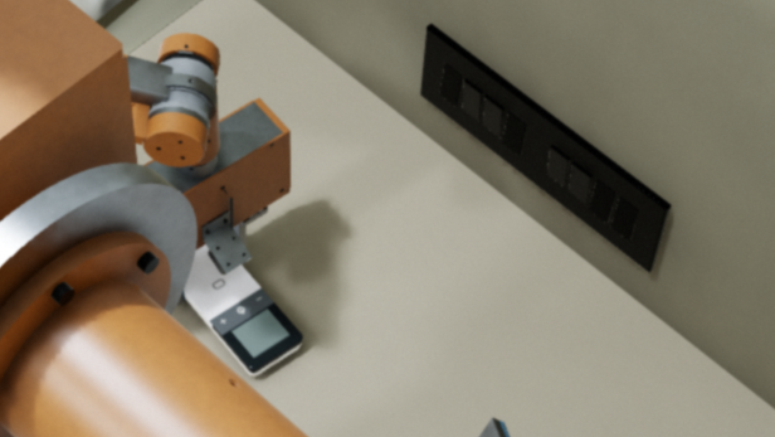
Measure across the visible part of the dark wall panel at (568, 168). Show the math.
True size: about 26.7 cm
Opposite edges: (423, 55), (661, 240)
Size in the image = sqrt((661 - 423)^2 + (240 - 55)^2) = 301 px
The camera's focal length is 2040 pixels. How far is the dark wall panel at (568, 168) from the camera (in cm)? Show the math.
Depth = focal length * true size / size in the image = 2040 * 26.7 / 301 = 181.0 cm
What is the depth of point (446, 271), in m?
1.80
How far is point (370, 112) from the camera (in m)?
1.89
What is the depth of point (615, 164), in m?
1.67
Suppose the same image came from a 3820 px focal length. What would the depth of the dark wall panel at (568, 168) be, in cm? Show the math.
Depth = focal length * true size / size in the image = 3820 * 26.7 / 301 = 338.9 cm
